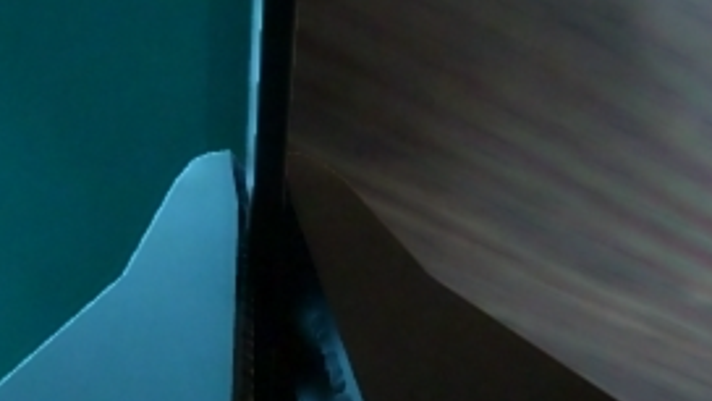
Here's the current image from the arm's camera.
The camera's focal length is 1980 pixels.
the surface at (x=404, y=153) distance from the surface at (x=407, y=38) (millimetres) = 19
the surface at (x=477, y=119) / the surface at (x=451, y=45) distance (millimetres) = 12
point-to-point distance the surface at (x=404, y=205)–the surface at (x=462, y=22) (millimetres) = 32
